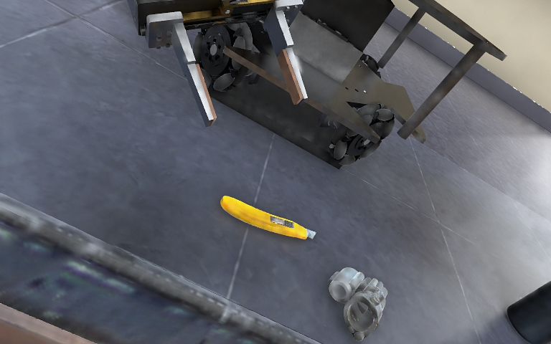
viewer distance to pixel x=363, y=110:
665 mm
more distant: pixel x=265, y=72 or pixel x=506, y=145:
pixel x=506, y=145
more distant: the grey metal carburetor seen at x=360, y=298 or pixel x=278, y=116:
pixel x=278, y=116
the yellow utility knife seen at x=245, y=213 observed depth:
505 mm
pixel x=428, y=125 z distance from camera:
1348 mm
camera-to-pixel x=543, y=203 distance:
1373 mm
distance camera to pixel x=253, y=19:
350 mm
